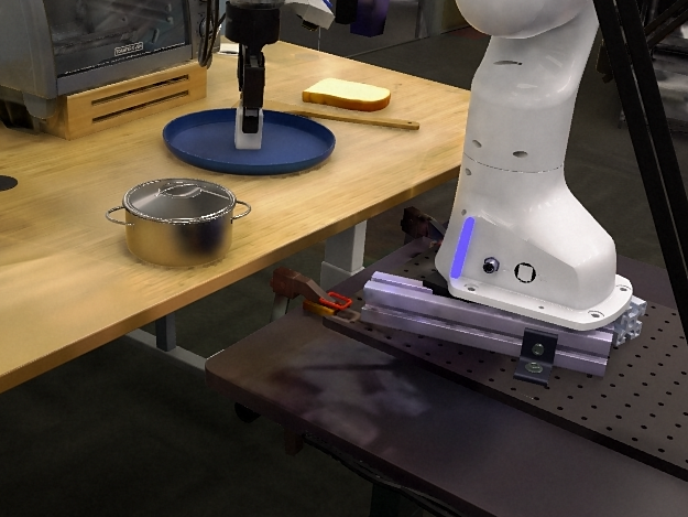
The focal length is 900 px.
> The blue plate @ (285,142) — depth, in centimetres? Answer in a sentence.
The depth is 131.3cm.
> Compute the depth of the wooden spatula @ (407,125) in camera coordinates. (in centimetres) Tell me briefly.
Roughly 140.9cm from the viewpoint.
> Which one is closer to the lens, the pot @ (170,250) or the white bread slice @ (346,97), in this image? Answer in a sentence.
Pretty sure it's the pot.
> If you measured straight from the pot @ (170,250) to pixel (443,387) with a ruler, what would you get, in centimetres? Tell me briefly.
About 31.7cm.
> Can you tell if the silver lid @ (151,202) is more than 48cm away from the camera? Reply YES or NO.
YES
> Less than 100cm from the camera: is that where pixel (659,499) is? Reply YES or NO.
YES
> nearer the camera? pixel (80,407) or pixel (443,387)
Answer in a sentence.
It's pixel (443,387).
